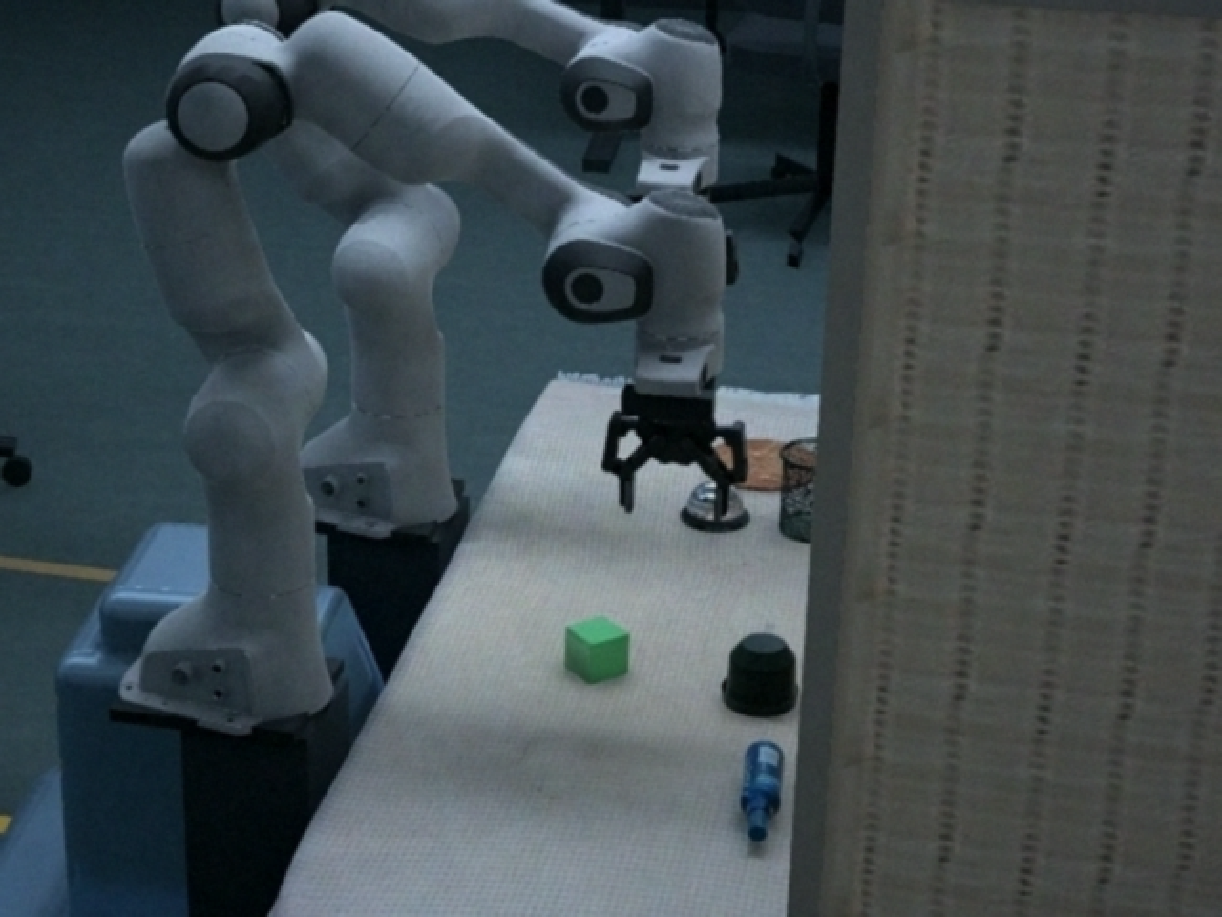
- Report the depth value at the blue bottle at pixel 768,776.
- Approx. 2.80 m
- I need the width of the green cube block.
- Approx. 0.07 m
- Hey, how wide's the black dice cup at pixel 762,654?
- Approx. 0.07 m
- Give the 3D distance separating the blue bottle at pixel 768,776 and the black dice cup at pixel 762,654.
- Approx. 0.21 m
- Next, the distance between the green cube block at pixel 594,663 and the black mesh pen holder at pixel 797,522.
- Approx. 0.45 m
